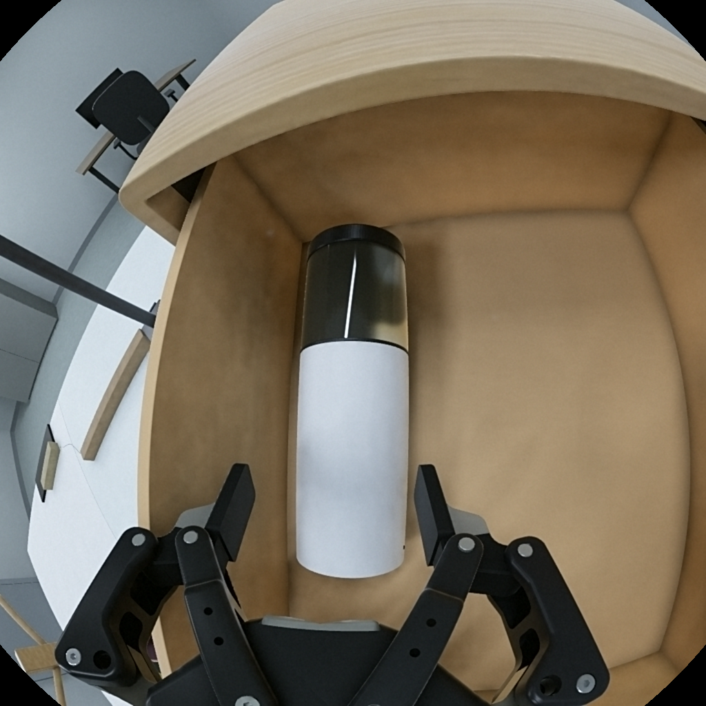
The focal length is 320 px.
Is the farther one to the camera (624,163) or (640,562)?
(624,163)

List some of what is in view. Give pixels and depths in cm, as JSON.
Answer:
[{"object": "beige rectangular block", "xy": [49, 462], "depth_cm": 58.0}, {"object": "white cylinder bottle", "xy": [370, 428], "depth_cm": 13.6}]

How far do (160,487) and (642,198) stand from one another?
0.339 m

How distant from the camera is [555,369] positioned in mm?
164

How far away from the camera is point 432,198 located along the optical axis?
7.78 inches

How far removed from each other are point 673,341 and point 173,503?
0.305m

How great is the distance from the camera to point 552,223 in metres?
0.188

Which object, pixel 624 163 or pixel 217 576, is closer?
pixel 217 576

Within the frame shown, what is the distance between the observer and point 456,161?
163 mm

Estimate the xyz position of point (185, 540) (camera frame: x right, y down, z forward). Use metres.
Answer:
(-0.052, 0.058, 0.077)

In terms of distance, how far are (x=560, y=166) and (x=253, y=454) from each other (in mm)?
263

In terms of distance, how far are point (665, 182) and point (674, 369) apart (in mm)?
126

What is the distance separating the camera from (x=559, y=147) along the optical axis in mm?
135

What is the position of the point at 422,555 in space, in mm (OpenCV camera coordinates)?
(41, 120, 158)

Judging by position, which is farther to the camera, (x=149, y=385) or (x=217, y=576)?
(x=149, y=385)

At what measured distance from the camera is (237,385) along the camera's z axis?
16.0cm

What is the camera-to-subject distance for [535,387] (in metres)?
0.166

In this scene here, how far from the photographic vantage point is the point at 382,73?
6.9cm
